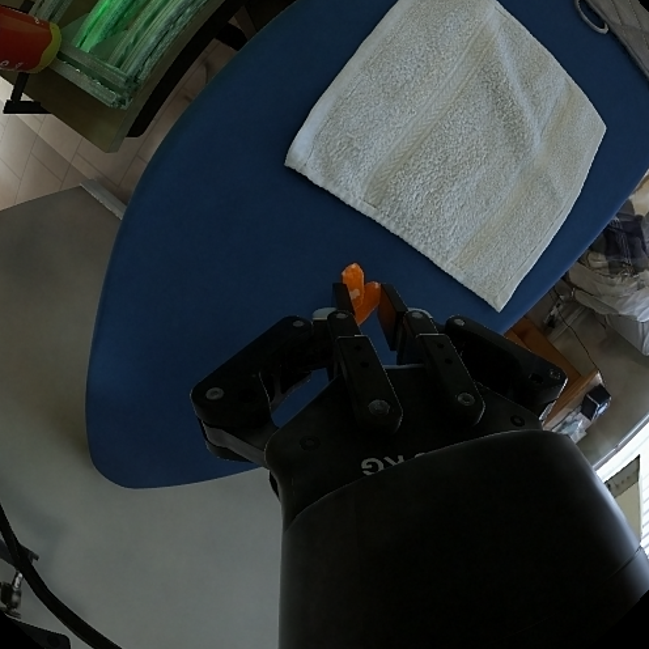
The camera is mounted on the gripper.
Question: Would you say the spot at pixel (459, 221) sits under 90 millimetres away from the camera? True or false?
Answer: False

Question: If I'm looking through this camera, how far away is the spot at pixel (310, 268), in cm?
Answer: Around 23.2 centimetres.

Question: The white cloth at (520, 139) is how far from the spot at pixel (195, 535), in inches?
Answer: It comes to 29.8 inches.

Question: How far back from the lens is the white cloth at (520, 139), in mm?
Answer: Approximately 172 millimetres.

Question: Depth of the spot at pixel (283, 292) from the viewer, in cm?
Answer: Somewhere near 24.1 centimetres.

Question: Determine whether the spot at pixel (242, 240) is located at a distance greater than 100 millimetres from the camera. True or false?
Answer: True

